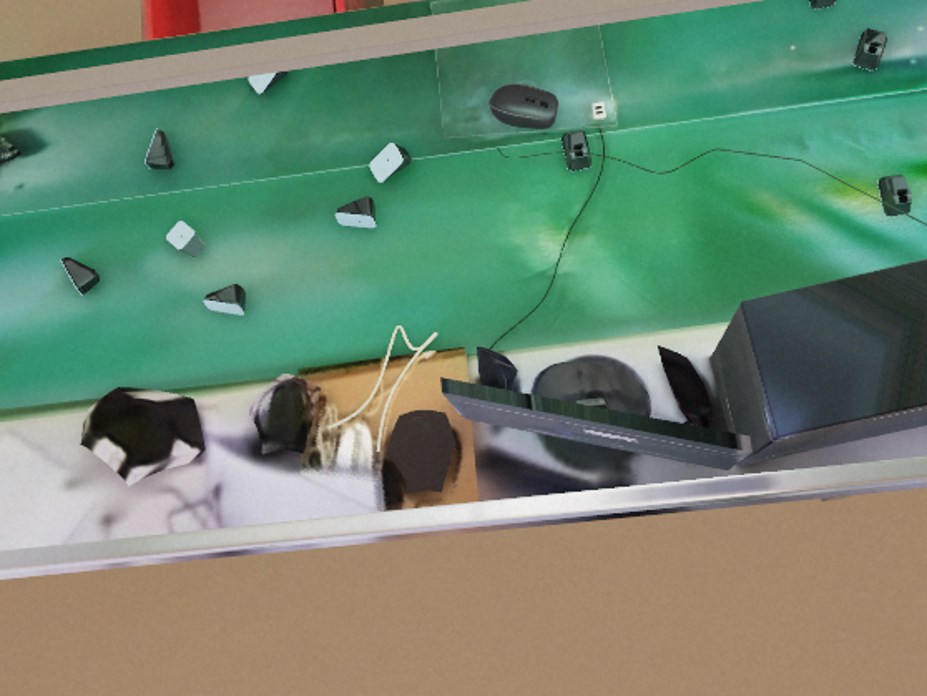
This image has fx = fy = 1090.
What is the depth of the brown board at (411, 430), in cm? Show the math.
Real span ≈ 28.1 cm
Edge pixels: (309, 439), (471, 425)
Span in pixels = √((471 − 309)² + (439 − 425)²) = 163 px
Distance from the camera = focal length × real span / span in pixels = 1090 × 28.1 / 163 = 187.9 cm
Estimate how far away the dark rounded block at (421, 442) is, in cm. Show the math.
Real span ≈ 13.6 cm
Edge pixels: (421, 410), (421, 491)
Span in pixels = 491 − 410 = 81 px
Distance from the camera = focal length × real span / span in pixels = 1090 × 13.6 / 81 = 183.0 cm
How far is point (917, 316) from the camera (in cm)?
140.6
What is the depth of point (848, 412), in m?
1.393
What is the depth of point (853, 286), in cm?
142.4
